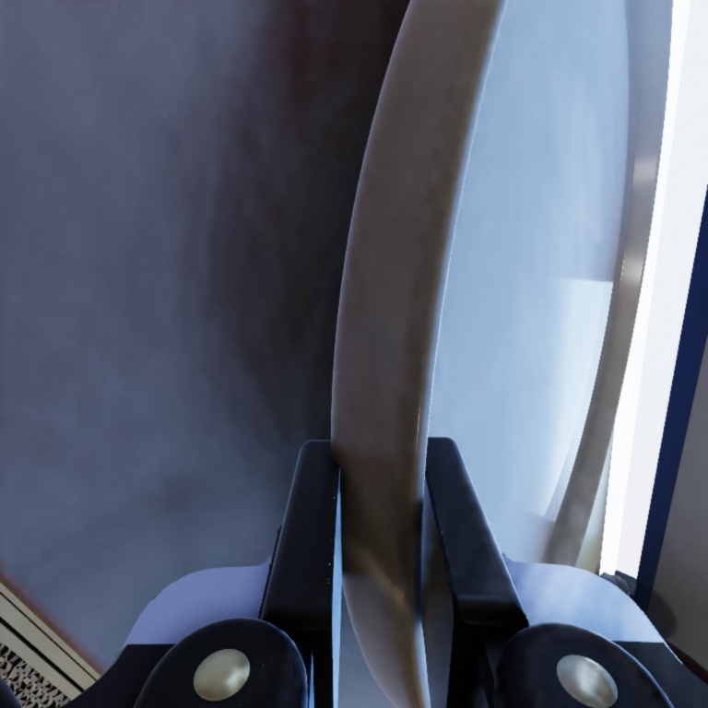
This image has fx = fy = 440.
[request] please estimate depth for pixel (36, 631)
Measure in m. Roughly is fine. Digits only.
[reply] 0.22
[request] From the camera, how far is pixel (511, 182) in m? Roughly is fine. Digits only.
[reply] 0.10
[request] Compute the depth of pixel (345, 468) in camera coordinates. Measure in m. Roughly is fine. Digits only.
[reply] 0.06
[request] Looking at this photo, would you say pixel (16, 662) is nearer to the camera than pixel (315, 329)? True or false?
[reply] false
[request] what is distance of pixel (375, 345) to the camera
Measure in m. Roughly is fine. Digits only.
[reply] 0.06
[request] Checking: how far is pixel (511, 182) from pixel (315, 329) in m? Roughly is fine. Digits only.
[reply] 0.06
